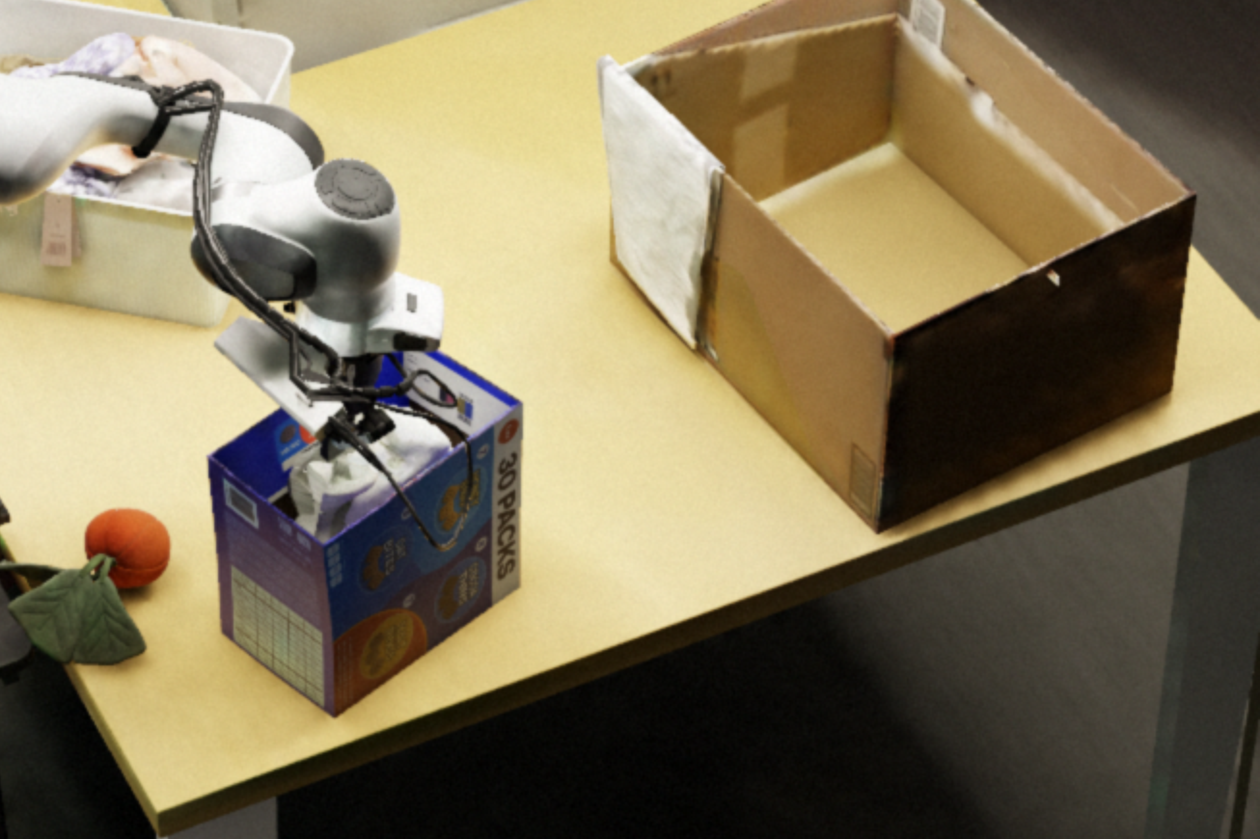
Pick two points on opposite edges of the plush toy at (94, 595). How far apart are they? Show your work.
Actual size ≈ 15.9 cm
Edges: (23, 630), (169, 559)
Size in pixels = √((169 - 23)² + (630 - 559)²) = 162 px
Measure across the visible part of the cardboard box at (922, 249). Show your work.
Actual size ≈ 55.4 cm
Edges: (703, 31), (1099, 426)
Size in pixels = √((1099 - 703)² + (426 - 31)²) = 559 px
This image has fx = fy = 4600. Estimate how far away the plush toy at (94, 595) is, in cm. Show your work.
Distance = focal length · actual size / size in pixels = 4600 · 15.9 / 162 = 451.5 cm
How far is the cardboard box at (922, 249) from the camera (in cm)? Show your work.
Distance = focal length · actual size / size in pixels = 4600 · 55.4 / 559 = 455.9 cm
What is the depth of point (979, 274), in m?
4.673
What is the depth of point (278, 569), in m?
4.188
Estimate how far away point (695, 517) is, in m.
4.440
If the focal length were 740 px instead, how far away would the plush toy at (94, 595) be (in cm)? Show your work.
Distance = focal length · actual size / size in pixels = 740 · 15.9 / 162 = 72.6 cm
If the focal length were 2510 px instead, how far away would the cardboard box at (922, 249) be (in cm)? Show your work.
Distance = focal length · actual size / size in pixels = 2510 · 55.4 / 559 = 248.8 cm
